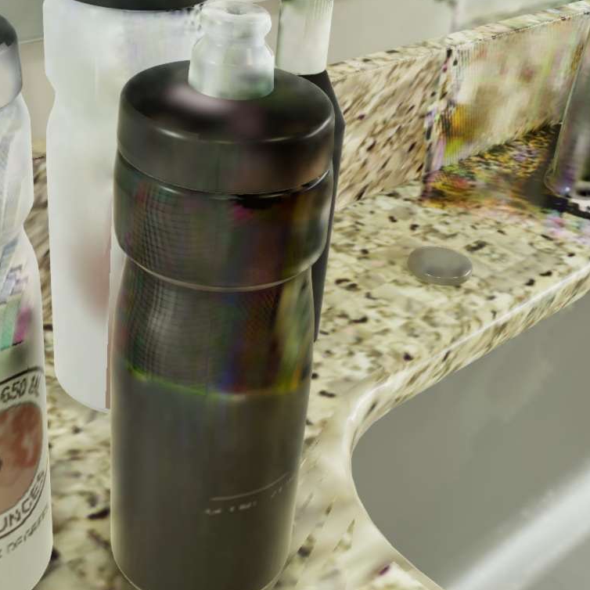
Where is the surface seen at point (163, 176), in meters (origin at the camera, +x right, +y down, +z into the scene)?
(-0.038, -0.035, 0.299)

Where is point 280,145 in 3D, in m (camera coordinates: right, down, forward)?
(-0.004, -0.043, 0.295)

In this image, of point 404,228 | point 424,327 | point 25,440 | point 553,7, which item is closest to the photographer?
point 25,440

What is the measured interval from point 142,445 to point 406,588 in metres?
0.134

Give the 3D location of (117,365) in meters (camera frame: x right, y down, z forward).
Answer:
(-0.061, 0.024, 0.351)

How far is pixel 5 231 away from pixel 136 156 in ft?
0.148

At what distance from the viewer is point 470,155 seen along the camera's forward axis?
785mm

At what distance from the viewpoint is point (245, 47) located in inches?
11.82

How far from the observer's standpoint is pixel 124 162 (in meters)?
0.312

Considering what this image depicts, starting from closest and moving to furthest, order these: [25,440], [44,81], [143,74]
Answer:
1. [143,74]
2. [25,440]
3. [44,81]

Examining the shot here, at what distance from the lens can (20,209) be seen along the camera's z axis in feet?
1.017

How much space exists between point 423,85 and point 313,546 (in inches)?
14.79

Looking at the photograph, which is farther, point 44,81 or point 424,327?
point 424,327

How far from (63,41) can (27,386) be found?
13.9 centimetres

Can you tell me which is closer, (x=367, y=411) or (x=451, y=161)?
(x=367, y=411)

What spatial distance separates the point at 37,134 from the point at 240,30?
0.253 m

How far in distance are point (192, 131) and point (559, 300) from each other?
41.2cm

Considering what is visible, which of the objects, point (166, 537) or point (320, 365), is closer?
point (166, 537)

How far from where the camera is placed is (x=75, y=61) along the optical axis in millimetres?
396

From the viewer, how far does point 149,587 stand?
38.8cm

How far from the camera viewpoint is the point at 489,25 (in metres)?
0.755

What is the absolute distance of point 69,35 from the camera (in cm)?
39.2

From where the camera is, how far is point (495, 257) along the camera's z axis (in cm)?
65.8
